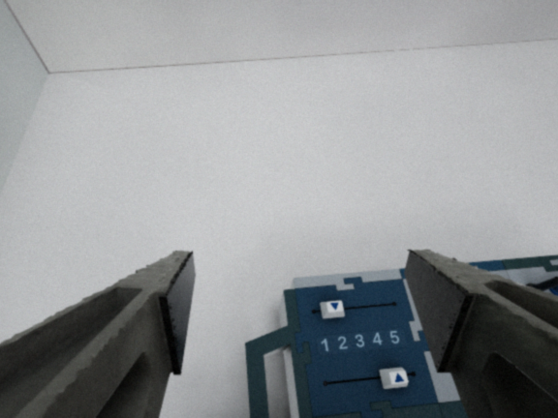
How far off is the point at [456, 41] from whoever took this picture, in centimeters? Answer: 60.3 centimeters
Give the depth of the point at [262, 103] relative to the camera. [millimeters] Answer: 523 millimeters
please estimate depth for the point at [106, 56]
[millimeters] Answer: 519 millimeters
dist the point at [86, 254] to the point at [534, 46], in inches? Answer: 30.9 inches
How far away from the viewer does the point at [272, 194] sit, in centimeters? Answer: 44.9 centimeters
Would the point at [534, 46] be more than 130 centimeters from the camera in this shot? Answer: Nope
